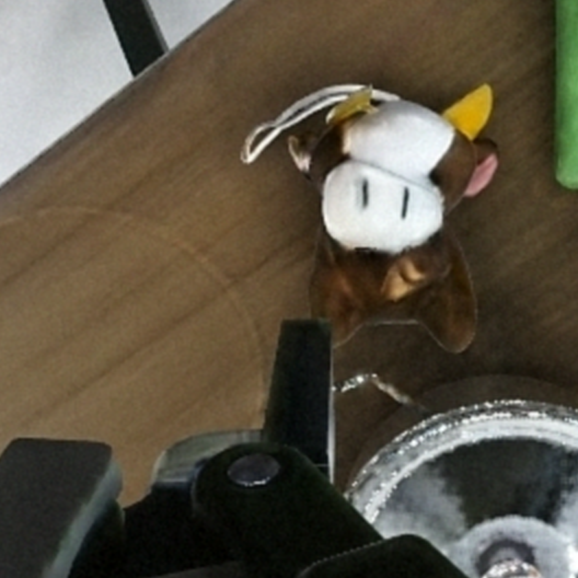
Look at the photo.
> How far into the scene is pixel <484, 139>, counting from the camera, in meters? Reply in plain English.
I'd estimate 0.316 metres.
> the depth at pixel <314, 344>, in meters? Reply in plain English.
Somewhere near 0.153 metres.
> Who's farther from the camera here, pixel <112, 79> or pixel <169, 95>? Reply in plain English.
Farther: pixel <112, 79>
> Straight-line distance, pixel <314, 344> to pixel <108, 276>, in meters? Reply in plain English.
Just about 0.192 metres.
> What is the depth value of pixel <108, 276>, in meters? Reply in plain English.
Estimated at 0.338 metres.
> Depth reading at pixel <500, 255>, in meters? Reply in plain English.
I'd say 0.331 metres.
